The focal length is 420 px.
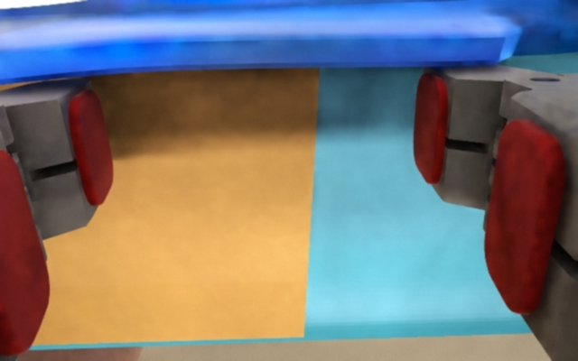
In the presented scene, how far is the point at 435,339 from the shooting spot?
129.6 cm

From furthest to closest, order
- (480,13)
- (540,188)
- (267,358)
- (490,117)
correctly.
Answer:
(267,358) > (480,13) > (490,117) > (540,188)

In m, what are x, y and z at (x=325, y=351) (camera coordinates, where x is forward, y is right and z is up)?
(1.285, 0.112, -0.525)

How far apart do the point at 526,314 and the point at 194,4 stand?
0.128 m

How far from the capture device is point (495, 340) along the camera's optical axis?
131.6 centimetres

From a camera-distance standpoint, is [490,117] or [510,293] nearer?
[510,293]

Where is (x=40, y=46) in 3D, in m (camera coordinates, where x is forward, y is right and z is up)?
(0.111, -0.066, 0.036)

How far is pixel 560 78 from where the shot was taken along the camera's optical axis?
0.092 meters

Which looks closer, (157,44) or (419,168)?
(157,44)

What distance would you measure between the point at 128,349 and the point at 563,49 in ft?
1.114

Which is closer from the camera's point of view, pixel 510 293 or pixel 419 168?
pixel 510 293

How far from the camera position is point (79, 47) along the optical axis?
110 millimetres

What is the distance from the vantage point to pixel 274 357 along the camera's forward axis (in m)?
1.281

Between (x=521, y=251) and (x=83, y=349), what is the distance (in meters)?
0.301

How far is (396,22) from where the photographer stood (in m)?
0.122

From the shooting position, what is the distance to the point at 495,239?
0.078m

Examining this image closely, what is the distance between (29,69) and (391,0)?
114 millimetres

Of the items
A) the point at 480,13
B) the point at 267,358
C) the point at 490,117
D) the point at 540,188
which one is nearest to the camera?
the point at 540,188

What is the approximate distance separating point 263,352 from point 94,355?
1.057m

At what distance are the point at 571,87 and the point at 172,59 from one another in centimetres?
9.2

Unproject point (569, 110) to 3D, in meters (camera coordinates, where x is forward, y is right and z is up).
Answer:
(0.063, 0.042, 0.010)

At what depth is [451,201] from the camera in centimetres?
11.7

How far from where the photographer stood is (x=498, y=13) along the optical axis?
0.136 meters
